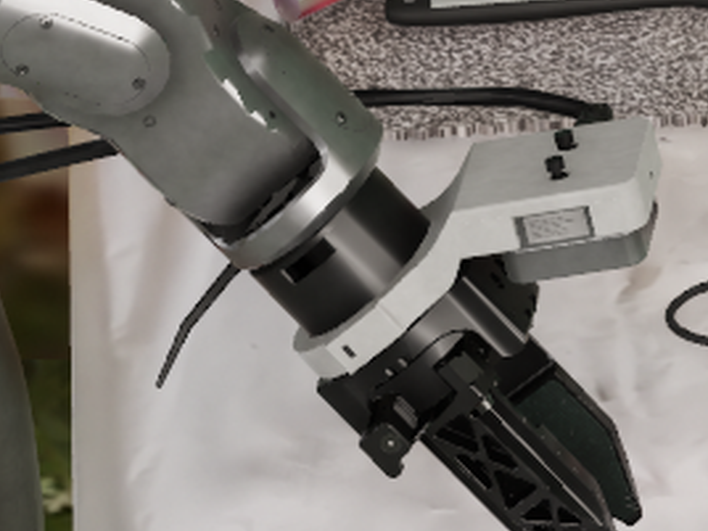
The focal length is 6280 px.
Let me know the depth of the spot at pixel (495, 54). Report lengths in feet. 7.2 feet
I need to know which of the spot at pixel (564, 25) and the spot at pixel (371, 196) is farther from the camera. the spot at pixel (564, 25)
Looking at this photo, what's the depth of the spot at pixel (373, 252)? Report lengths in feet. 6.0 feet
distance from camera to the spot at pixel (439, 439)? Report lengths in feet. 6.0 feet
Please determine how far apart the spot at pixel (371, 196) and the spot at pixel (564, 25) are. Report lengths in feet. 1.2 feet
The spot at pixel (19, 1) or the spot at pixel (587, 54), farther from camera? the spot at pixel (587, 54)
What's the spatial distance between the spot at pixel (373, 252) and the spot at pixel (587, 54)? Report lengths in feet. 1.2 feet
